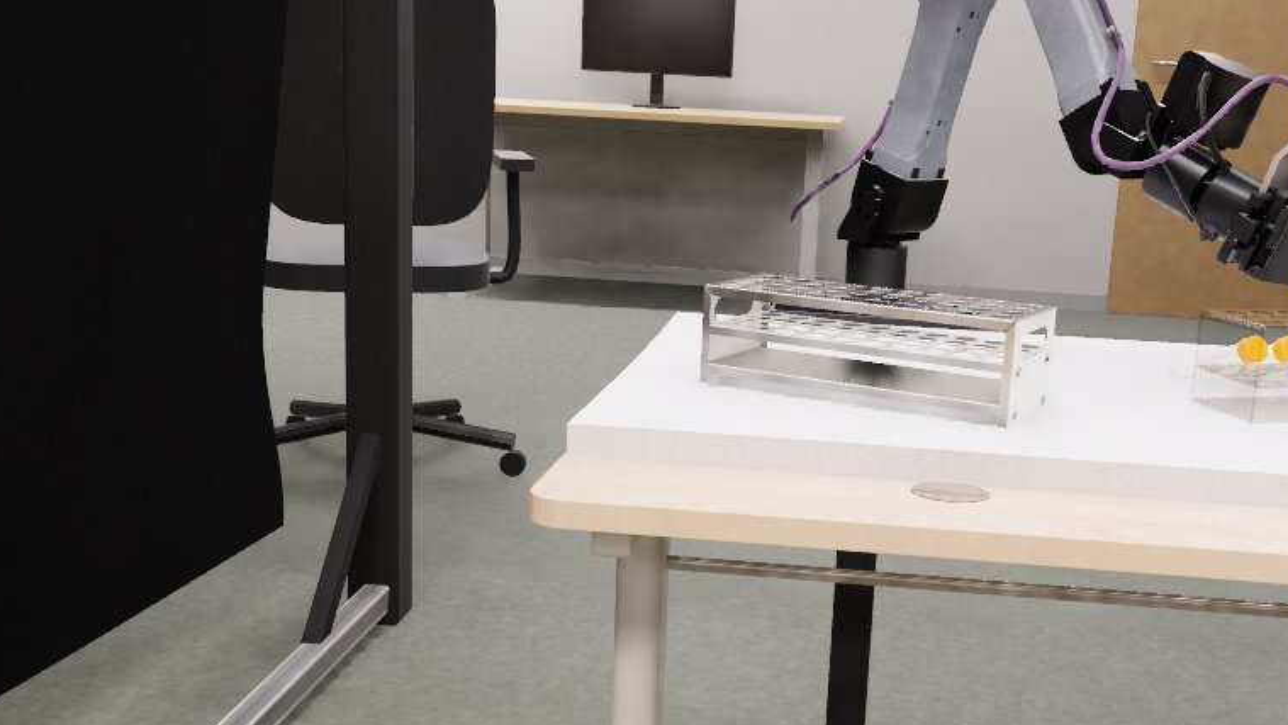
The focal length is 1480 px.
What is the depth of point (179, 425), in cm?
208.0
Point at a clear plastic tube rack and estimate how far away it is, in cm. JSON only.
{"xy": [1217, 389], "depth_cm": 110.3}
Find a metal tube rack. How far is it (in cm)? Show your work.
Position in the image: (730, 342)
Edge pixels: (702, 330), (1050, 369)
Span in pixels = √((1050 − 702)² + (369 − 330)²) = 350 px
Physical span ≈ 25.8 cm
Depth = focal length × physical span ÷ span in pixels = 1480 × 25.8 ÷ 350 = 109.1 cm
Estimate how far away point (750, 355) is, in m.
1.165
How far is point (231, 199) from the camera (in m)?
2.129
